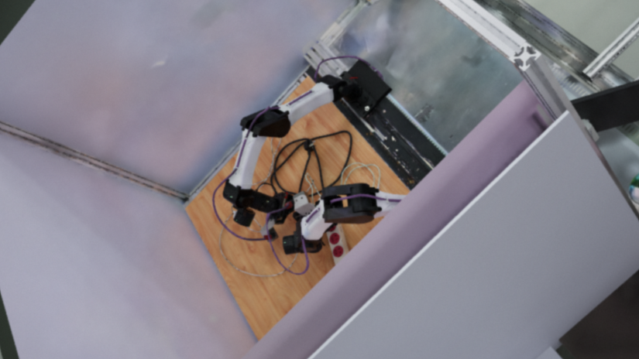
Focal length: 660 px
Looking through the camera, pixel (505, 234) is about 1.05 m away.
In camera coordinates, pixel (337, 88) has a depth of 2.11 m.
Between pixel (243, 307) and pixel (601, 275), the greater distance from the camera belongs to pixel (243, 307).
